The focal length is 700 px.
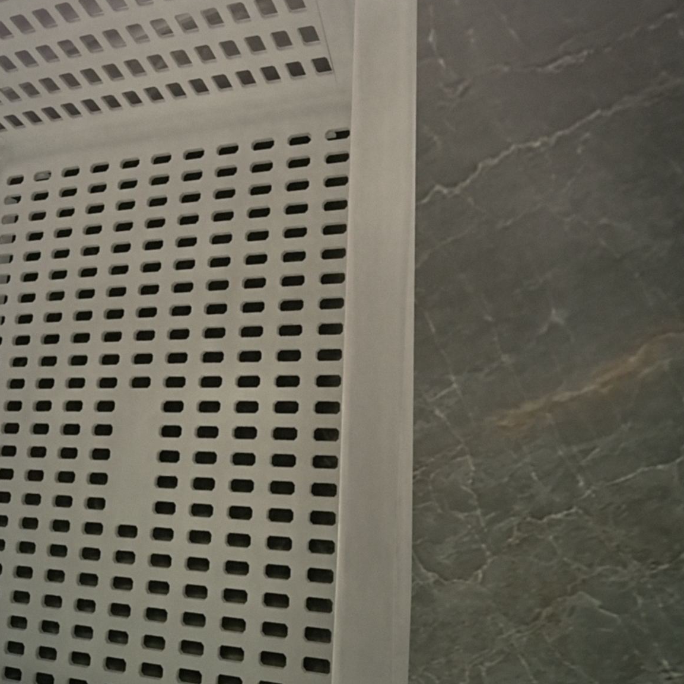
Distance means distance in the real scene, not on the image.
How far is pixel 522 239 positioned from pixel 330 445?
0.097 m

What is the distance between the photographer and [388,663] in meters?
0.126

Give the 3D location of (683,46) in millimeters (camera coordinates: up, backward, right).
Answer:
(98, -236, 114)

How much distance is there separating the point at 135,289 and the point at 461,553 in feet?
0.532

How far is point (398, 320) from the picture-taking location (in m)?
0.138

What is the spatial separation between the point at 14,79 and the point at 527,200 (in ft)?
0.685

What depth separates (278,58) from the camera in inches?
10.07

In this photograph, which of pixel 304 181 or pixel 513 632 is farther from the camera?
pixel 304 181

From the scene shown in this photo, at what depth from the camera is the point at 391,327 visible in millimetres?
138

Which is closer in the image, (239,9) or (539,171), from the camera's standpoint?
(539,171)

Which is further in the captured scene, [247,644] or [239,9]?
[239,9]

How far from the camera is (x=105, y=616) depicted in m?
0.260

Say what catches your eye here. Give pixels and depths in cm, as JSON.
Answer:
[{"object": "white plastic basket", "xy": [375, 194], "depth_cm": 14.5}]

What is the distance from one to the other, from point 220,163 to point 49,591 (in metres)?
0.181

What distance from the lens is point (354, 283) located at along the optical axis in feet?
0.468

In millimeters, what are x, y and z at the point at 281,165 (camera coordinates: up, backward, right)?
(68, -272, -24)

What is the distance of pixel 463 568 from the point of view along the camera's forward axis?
229 millimetres

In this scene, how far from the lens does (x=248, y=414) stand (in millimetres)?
256
